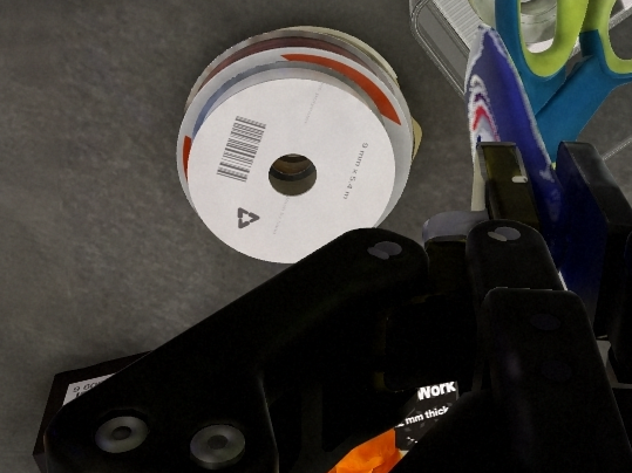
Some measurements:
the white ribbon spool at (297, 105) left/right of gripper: left
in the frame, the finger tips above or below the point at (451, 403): above
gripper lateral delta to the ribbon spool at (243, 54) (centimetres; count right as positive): -8.8
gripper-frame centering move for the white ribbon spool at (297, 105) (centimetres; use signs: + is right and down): -6.3, 3.4
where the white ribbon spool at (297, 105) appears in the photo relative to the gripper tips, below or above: above
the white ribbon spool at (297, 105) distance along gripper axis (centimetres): 15.0
